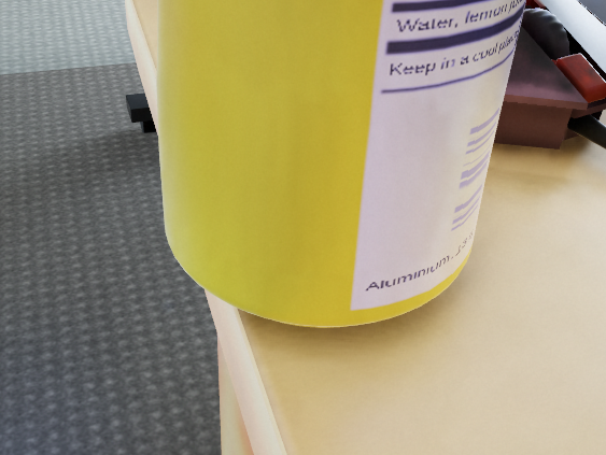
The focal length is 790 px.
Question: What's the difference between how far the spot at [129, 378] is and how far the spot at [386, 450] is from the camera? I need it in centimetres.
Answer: 101.7 cm

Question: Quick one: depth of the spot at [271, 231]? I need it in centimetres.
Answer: 13.4 cm

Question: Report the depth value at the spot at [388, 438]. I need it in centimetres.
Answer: 13.5 cm

